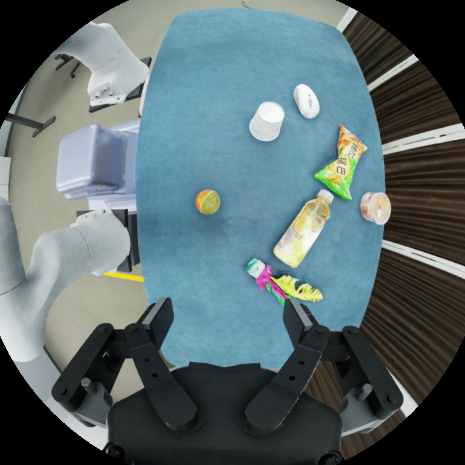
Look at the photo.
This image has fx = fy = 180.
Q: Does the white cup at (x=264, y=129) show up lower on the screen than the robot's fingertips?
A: Nope.
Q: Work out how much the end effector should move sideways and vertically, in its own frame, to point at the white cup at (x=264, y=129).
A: It's 7.0 cm to the right and 24.0 cm up in the gripper's frame.
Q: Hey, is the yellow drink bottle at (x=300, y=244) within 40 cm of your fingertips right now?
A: yep
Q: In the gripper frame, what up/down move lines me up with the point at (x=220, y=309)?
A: In the gripper's frame, the vertical correction needed to align with the point at (x=220, y=309) is 19.5 cm down.
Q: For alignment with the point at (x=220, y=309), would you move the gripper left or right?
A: Pretty sure it's left.
